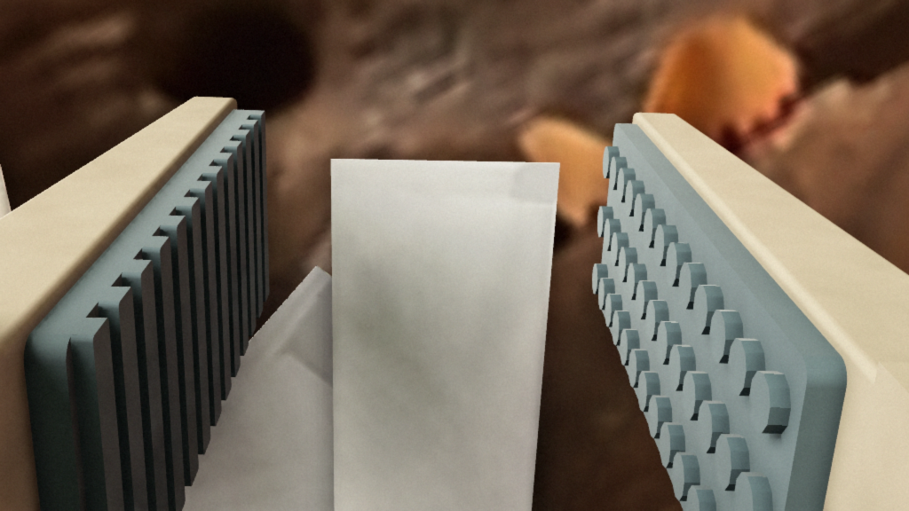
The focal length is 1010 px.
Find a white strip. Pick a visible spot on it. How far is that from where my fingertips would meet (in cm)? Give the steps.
Where the fingertips would meet: pixel (433, 209), depth ≈ 10.1 cm
White strip: pixel (463, 323), depth ≈ 11.3 cm
Forward = object depth − fingertip depth = 11.3 − 10.1 = 1.2 cm
Right of the fingertips ≈ 0.3 cm
Down from the fingertips ≈ 1.2 cm
Total distance = √(forward² + right² + down²) = √(1.2² + 0.3² + 1.2²) = 1.7 cm
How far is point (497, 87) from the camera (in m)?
0.112
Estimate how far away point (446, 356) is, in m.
0.114
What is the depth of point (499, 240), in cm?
11.0
